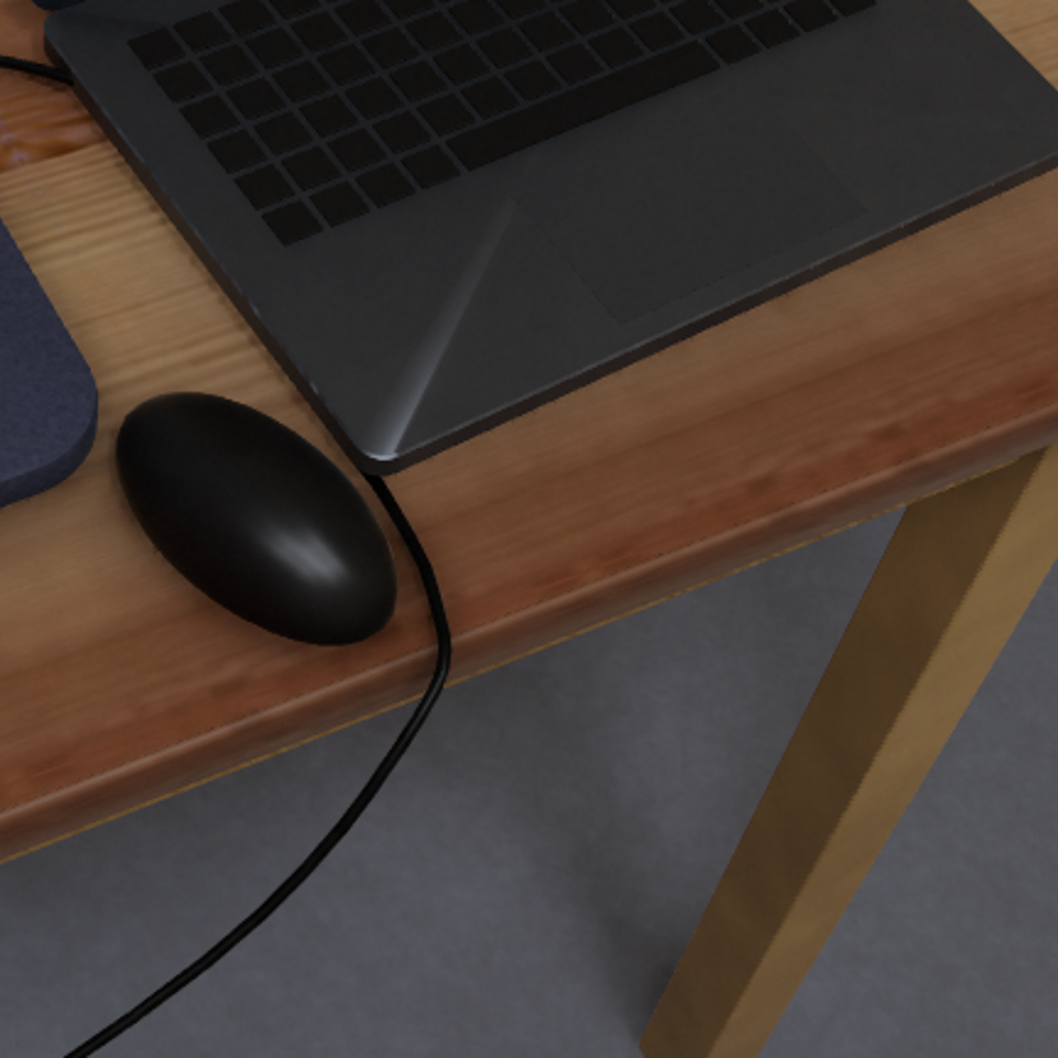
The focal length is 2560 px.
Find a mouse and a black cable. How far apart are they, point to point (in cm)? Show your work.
Mouse: pixel (312, 547), depth ≈ 76.8 cm
Black cable: pixel (353, 814), depth ≈ 78.1 cm
Offset across the image ≈ 8.2 cm
Depth offset = 78.1 − 76.8 = 1.3 cm
Total distance = √(offset across the image² + depth offset²) = √(8.2² + 1.3²) = 8.3 cm
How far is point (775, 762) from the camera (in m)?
1.678
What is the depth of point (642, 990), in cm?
156.4
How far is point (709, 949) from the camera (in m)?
1.402
